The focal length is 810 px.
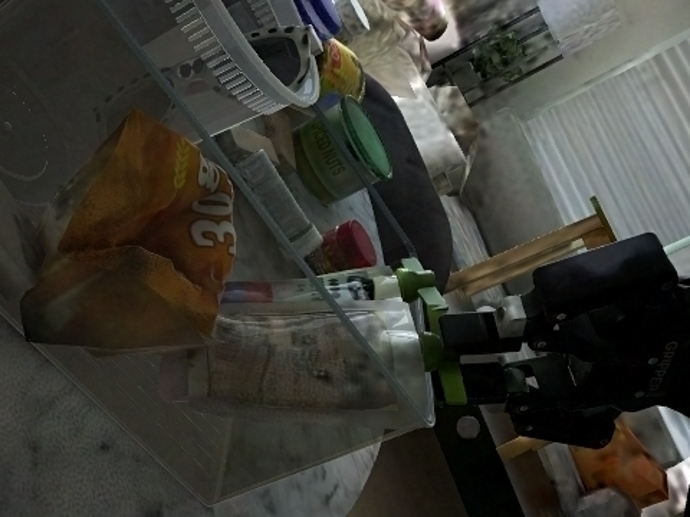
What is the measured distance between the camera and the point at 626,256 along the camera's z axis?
0.364 meters

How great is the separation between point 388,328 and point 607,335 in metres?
0.106

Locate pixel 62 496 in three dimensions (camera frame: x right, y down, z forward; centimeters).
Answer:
(-11.4, 9.6, 32.9)

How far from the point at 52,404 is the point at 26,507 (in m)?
0.049

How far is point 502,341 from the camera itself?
0.378 meters

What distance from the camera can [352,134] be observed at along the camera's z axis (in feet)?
2.424

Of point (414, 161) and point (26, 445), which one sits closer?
point (26, 445)

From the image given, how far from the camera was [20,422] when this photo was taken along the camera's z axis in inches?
12.86

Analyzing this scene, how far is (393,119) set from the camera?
40.92 inches

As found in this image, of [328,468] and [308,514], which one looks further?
[328,468]

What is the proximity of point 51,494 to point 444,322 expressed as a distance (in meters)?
0.187

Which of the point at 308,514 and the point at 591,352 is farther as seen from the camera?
the point at 308,514

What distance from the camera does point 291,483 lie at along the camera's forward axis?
498 millimetres

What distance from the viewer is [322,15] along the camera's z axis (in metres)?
0.513

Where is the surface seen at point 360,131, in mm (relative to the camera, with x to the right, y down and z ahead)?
(14, -119, 757)

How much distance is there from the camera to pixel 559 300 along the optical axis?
360mm
